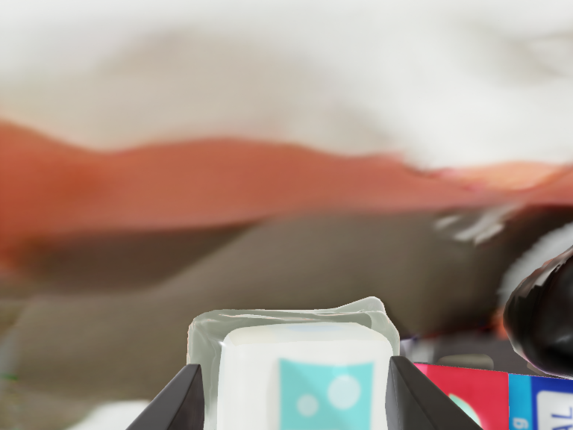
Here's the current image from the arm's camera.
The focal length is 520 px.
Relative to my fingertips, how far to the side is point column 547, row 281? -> Right by 7.9 cm
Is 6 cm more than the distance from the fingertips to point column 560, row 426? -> No
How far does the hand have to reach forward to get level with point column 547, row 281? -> 5.2 cm
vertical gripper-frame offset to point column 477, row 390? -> Down by 5.4 cm
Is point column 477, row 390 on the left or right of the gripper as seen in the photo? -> Right
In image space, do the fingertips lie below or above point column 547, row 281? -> Below
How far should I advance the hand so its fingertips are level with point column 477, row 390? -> 5.2 cm
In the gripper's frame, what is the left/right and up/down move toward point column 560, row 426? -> Right by 8.8 cm / down by 5.7 cm
